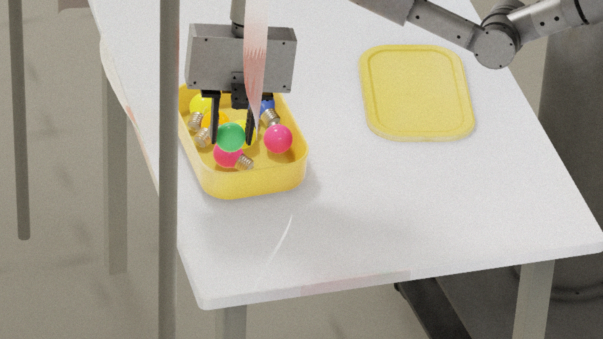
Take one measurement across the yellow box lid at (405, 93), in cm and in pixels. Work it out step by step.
Physical size: about 16.6 cm
Endpoints: (362, 93), (469, 93)
Size in pixels = 469 - 362 = 107 px
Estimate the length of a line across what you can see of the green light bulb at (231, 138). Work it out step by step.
Physical size: about 4.4 cm
Endpoints: (231, 121), (231, 152)
Size in pixels = 152 - 121 = 31 px
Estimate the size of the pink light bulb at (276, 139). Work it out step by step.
Physical size: about 4.3 cm
Endpoints: (270, 151), (285, 125)
Size in pixels = sqrt((285 - 270)^2 + (151 - 125)^2) = 30 px
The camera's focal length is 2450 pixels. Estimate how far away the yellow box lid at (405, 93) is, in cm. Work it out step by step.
Depth = focal length * physical size / size in pixels = 2450 * 16.6 / 107 = 380.1 cm
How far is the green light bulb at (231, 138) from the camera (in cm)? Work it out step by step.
Depth = focal length * physical size / size in pixels = 2450 * 4.4 / 31 = 347.7 cm
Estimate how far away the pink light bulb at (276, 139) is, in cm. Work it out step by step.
Depth = focal length * physical size / size in pixels = 2450 * 4.3 / 30 = 351.2 cm
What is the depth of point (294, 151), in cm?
364.5
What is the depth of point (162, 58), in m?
3.012
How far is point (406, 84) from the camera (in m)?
3.788
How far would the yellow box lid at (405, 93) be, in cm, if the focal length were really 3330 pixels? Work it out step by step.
Depth = focal length * physical size / size in pixels = 3330 * 16.6 / 107 = 516.6 cm
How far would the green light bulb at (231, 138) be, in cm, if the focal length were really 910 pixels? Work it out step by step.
Depth = focal length * physical size / size in pixels = 910 * 4.4 / 31 = 129.2 cm
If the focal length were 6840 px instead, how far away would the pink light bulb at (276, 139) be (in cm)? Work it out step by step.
Depth = focal length * physical size / size in pixels = 6840 * 4.3 / 30 = 980.4 cm
